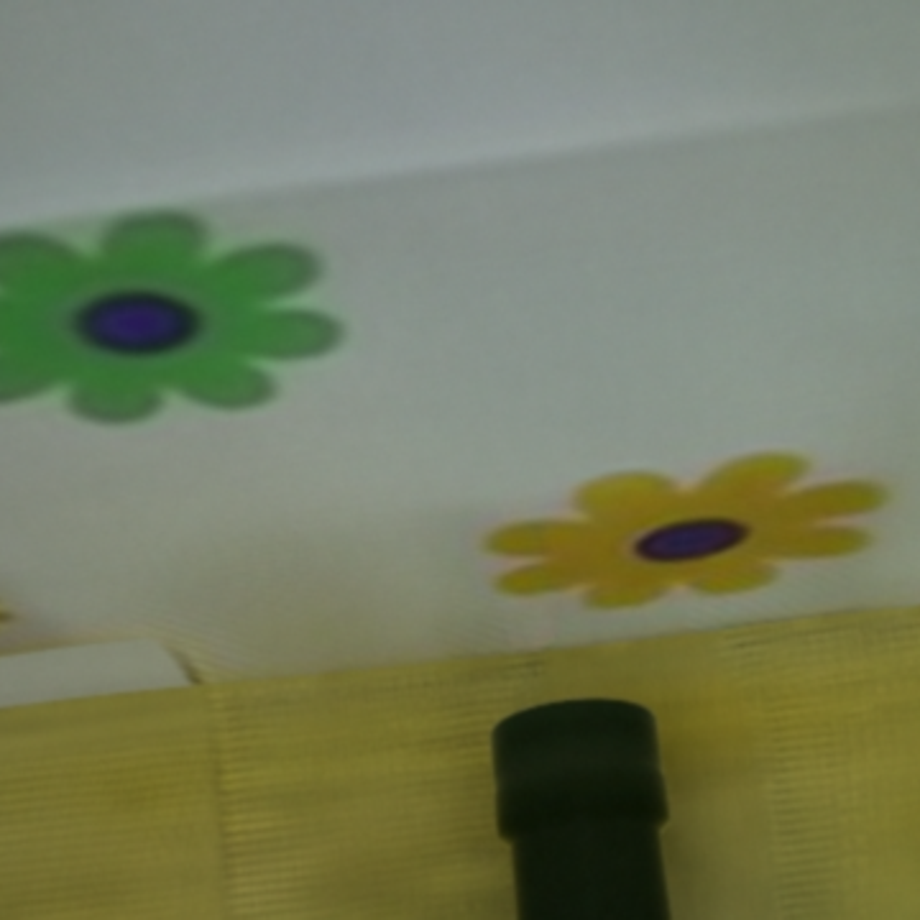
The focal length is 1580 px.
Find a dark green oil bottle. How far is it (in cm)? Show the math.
Pixel: (550, 803)
Edges: (493, 811), (669, 807)
Apparent size = √((669 - 493)² + (811 - 807)²) = 176 px
Physical size ≈ 3.2 cm
Distance = focal length × physical size / apparent size = 1580 × 3.2 / 176 = 28.7 cm
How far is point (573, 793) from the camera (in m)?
0.277
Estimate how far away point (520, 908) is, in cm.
27.9
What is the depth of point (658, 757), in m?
0.290
